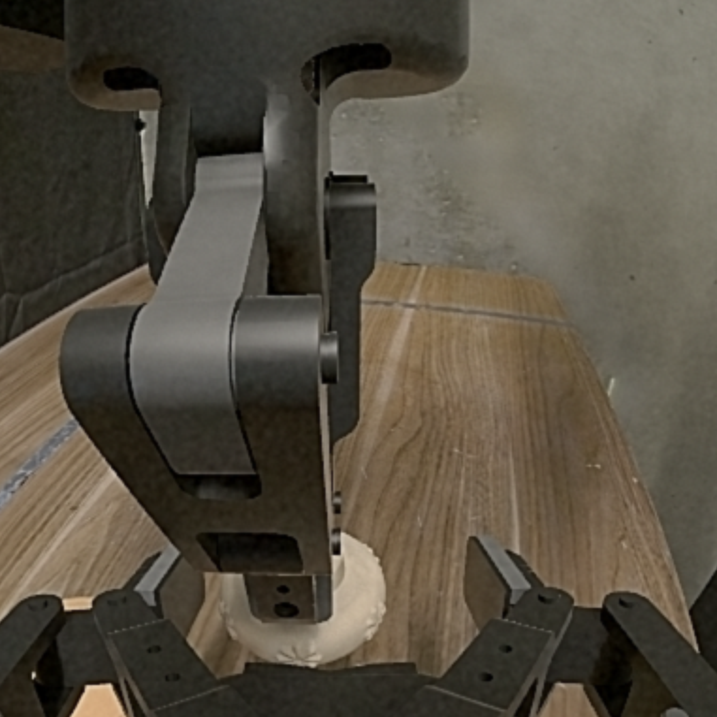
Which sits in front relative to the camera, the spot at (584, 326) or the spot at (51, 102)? the spot at (51, 102)
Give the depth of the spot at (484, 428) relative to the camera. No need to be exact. 16 inches
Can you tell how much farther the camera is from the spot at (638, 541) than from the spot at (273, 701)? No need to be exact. 8 inches
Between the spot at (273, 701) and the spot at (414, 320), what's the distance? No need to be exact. 22 inches
